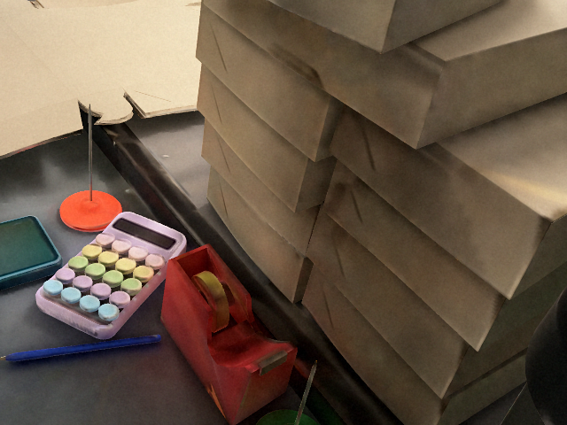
What is the distance between the camera and the lilac calculator at column 108, row 273? -> 65.9 cm
What is the distance between the camera and the red tape dispenser at column 253, row 365? -> 54.0 cm
What is the distance between the camera and the spot at column 22, row 154? -> 82.5 cm
What is the distance between the camera and the spot at column 434, row 10? -> 40.5 cm
What is the distance between the camera and the spot at column 102, row 85? -> 85.6 cm
